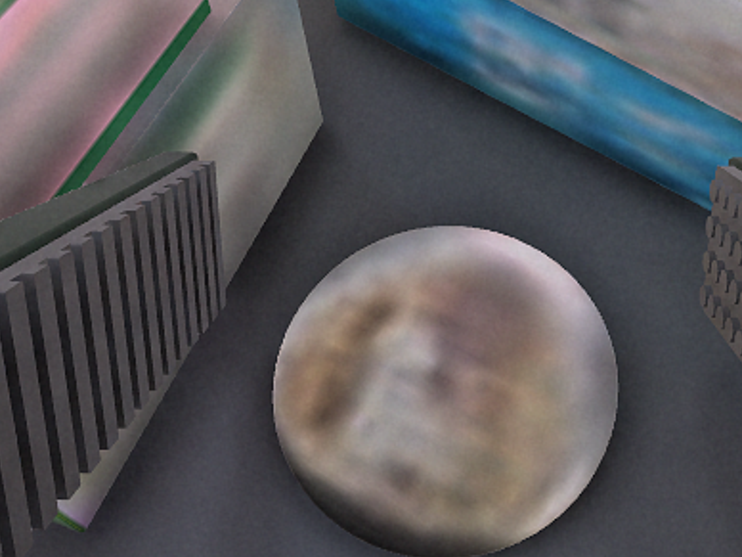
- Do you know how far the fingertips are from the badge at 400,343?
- 0.029 metres
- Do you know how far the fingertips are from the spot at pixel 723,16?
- 0.053 metres
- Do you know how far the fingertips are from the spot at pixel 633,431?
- 0.050 metres
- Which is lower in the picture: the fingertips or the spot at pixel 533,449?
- the spot at pixel 533,449
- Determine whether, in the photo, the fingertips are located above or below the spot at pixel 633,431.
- above
